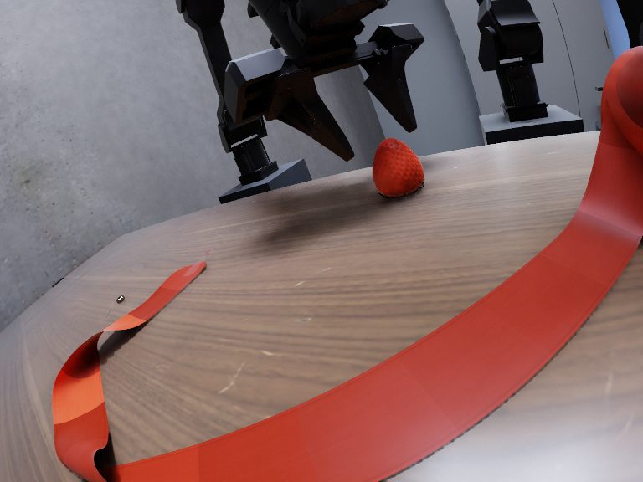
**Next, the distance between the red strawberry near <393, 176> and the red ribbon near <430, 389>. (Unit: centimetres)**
~17.0 cm.

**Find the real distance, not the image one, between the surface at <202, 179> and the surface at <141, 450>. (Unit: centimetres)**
~108.4 cm.

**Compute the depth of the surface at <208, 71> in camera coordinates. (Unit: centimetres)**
~109.7 cm.

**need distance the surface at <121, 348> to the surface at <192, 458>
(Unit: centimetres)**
~13.4 cm.

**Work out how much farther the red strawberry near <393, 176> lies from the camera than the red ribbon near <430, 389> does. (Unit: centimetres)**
~13.9 cm.

